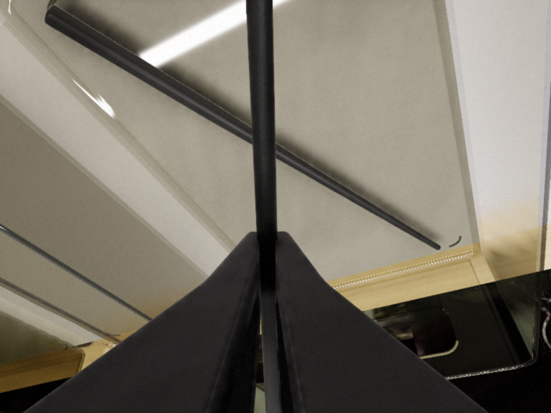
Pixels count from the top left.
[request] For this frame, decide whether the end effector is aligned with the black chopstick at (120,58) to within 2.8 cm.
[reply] Nope.
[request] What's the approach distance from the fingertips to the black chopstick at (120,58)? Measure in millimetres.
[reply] 76
